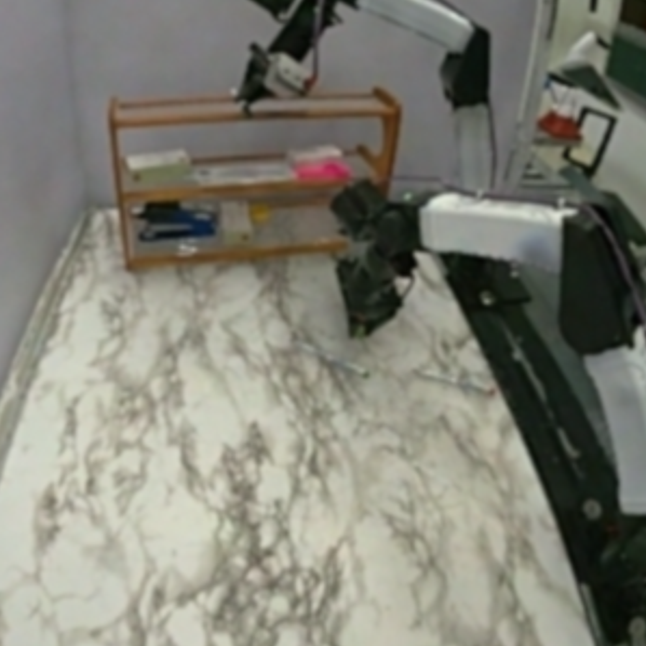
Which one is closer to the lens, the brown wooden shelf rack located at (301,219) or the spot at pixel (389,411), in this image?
spot at pixel (389,411)
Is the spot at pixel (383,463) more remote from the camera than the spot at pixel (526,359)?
nope
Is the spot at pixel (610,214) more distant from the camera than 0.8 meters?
nope
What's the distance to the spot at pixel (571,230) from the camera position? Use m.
0.399
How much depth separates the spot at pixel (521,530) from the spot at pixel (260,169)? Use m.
0.272
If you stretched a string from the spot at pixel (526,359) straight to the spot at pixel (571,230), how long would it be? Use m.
0.454
